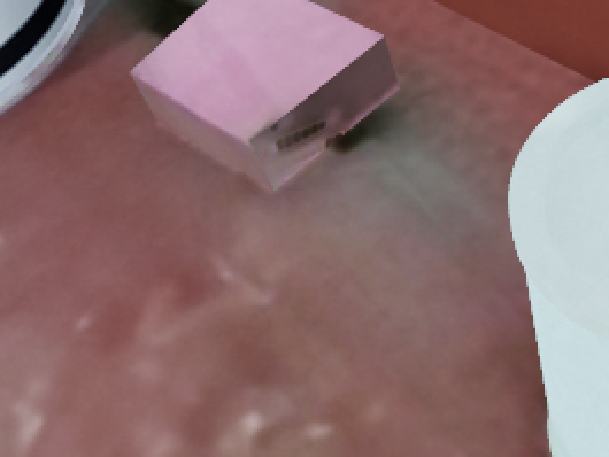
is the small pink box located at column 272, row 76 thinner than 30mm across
no
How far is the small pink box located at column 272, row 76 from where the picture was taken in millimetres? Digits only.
256
